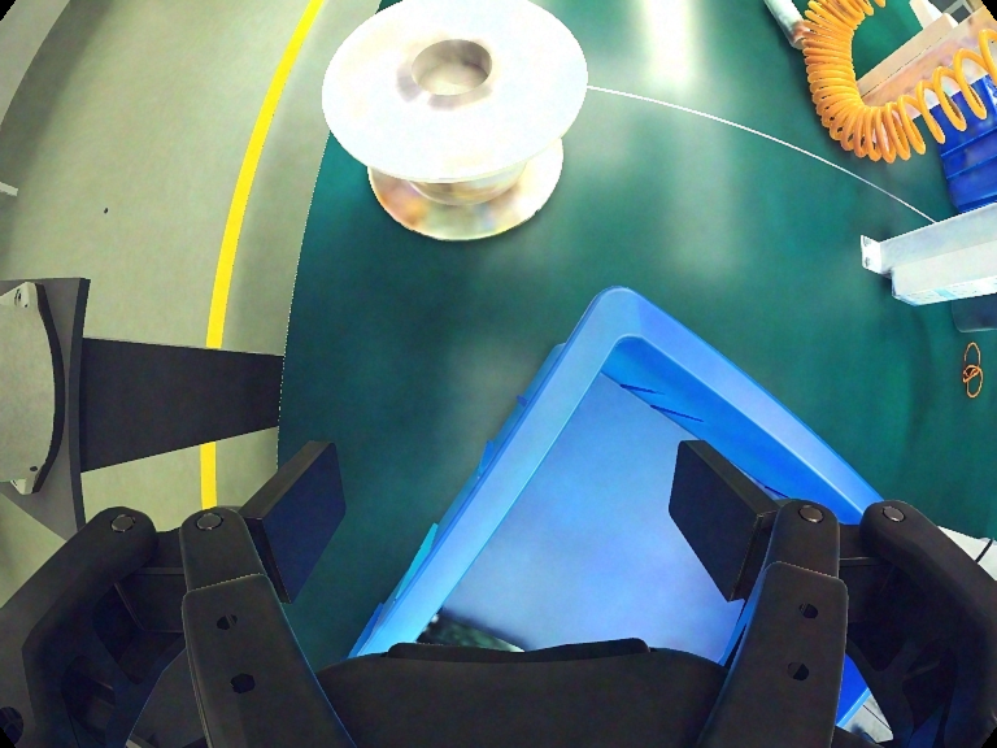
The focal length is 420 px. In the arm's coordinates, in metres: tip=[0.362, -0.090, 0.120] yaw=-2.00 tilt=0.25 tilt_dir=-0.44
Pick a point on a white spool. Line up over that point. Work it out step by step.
White spool: pixel (413, 92)
Going straight down, the gripper lands at: (500, 404)
Gap right in the image ≈ -0.052 m
Gap up in the image ≈ 0.187 m
Image right, in the arm's axes = (cos(yaw), sin(yaw)) = (cos(-2.00), sin(-2.00)) = (-0.416, -0.909)
Image up, in the arm's axes = (-sin(yaw), cos(yaw)) = (0.909, -0.416)
Move = gap right × image right + gap up × image up = -0.052 × (-0.416, -0.909) + 0.187 × (0.909, -0.416) = (0.192, -0.031) m
Target = tip + move = (0.362, -0.090) + (0.192, -0.031) = (0.554, -0.121) m
Distance to move = √(0.192² + (-0.031)²) = 0.194 m
Lined up before the move (within 0.02 m)? 0.194 ≥ 0.02, so no
